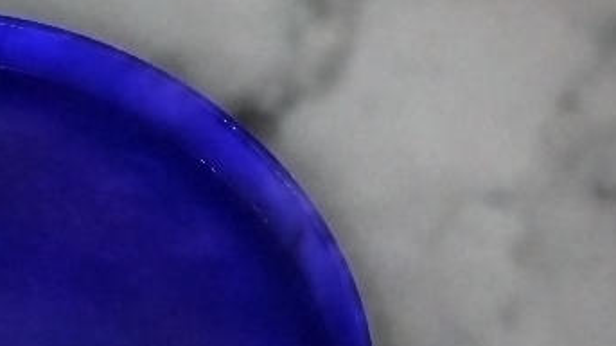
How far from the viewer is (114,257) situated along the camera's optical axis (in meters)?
0.476

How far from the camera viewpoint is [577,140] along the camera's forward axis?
50.3cm

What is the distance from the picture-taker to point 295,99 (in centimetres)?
49.7

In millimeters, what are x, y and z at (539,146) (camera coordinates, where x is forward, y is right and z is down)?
(501, 27, -3)

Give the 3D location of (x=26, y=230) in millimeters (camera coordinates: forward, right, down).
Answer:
(475, -31, 6)

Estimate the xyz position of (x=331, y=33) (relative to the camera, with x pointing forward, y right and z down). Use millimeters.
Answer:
(504, 3, -16)

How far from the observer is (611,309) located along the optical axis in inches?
19.29

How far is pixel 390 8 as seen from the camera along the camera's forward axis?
0.508 m

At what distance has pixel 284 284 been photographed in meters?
0.479

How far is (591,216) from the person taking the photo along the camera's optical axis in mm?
497

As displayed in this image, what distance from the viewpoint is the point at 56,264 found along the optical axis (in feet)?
1.553

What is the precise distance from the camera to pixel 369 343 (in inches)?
18.44
